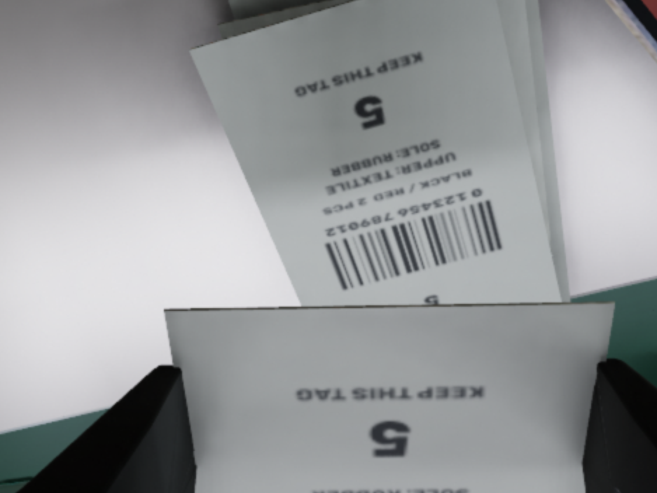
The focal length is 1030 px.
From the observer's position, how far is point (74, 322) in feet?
0.664

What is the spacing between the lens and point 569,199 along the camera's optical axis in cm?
18.9

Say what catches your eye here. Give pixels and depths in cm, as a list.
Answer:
- white barcode tag (353, 168): 17.1 cm

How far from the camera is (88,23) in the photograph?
16.4cm

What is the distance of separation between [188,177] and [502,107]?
5.6 cm

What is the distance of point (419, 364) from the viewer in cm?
10.9

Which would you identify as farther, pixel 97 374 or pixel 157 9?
pixel 97 374

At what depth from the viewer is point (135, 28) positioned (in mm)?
165

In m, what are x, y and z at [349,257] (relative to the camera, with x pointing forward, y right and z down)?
(0.182, 0.004, 0.002)

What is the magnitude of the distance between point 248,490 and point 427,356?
2.9 cm

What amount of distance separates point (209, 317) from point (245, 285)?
0.302ft

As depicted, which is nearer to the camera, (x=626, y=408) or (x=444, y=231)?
(x=626, y=408)

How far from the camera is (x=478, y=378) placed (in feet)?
0.361

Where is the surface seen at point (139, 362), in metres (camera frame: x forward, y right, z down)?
(0.210, -0.038, 0.023)

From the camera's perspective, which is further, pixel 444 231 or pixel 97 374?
pixel 97 374

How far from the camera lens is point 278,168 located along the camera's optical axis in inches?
6.71

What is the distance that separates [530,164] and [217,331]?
0.268 feet

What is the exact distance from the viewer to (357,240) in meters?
0.180
